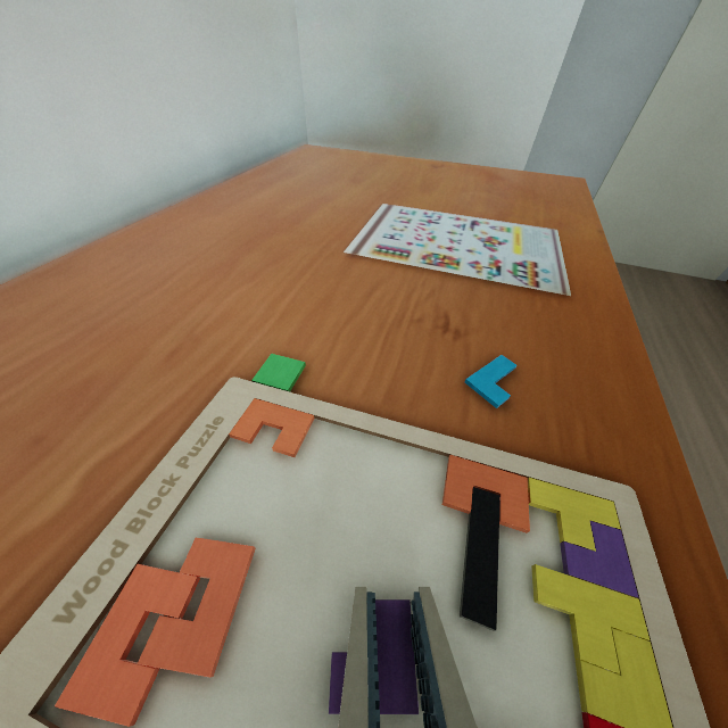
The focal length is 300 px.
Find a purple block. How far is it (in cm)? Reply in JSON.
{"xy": [606, 542], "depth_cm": 15.3}
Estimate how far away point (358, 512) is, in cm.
16.4
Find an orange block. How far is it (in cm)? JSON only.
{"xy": [199, 659], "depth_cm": 11.9}
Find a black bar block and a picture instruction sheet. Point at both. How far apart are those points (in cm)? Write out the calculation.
Black bar block: pixel (485, 613), depth ≈ 13.2 cm
Picture instruction sheet: pixel (513, 249), depth ≈ 37.6 cm
Gap in the image plane ≈ 28.5 cm
Depth gap = 37.6 − 13.2 = 24.4 cm
Straight-line distance = √(gap in the image plane² + depth gap²) = √(28.5² + 24.4²) = 37.5 cm
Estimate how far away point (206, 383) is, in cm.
22.7
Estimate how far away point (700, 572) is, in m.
0.15
